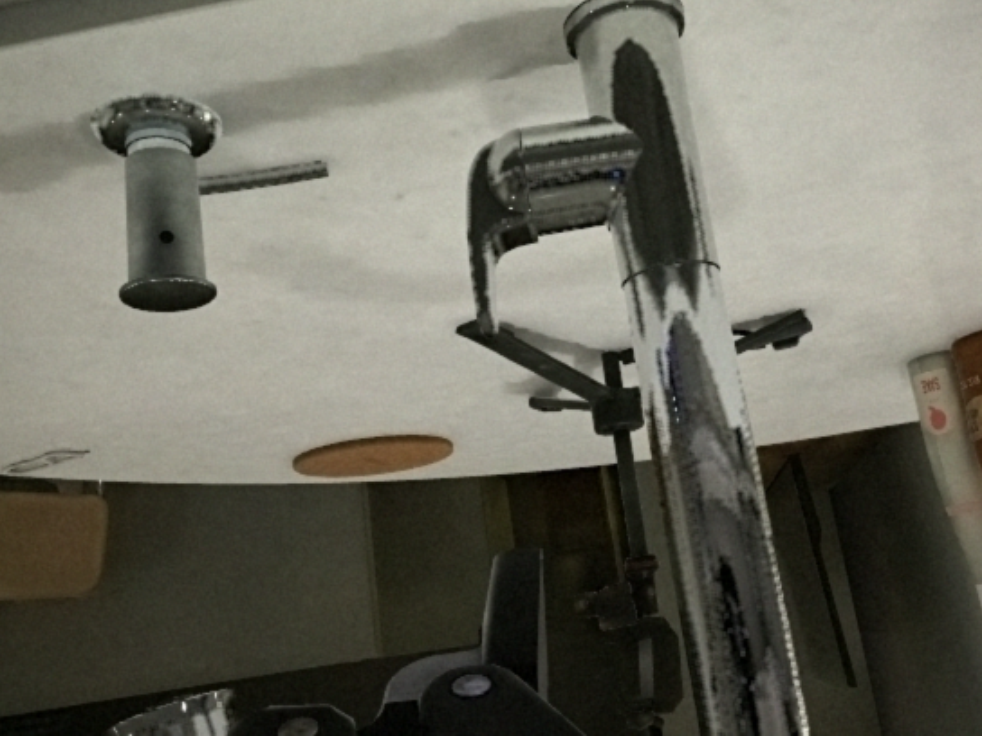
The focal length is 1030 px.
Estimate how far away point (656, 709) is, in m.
0.816
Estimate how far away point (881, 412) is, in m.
1.458
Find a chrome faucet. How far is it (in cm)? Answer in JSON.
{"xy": [676, 336], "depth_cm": 37.3}
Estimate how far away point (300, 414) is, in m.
0.971
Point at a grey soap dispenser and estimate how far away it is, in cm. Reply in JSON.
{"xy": [152, 208], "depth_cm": 42.0}
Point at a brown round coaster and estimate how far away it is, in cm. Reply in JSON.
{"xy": [423, 453], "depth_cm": 119.3}
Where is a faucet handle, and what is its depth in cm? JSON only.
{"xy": [499, 184], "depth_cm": 39.5}
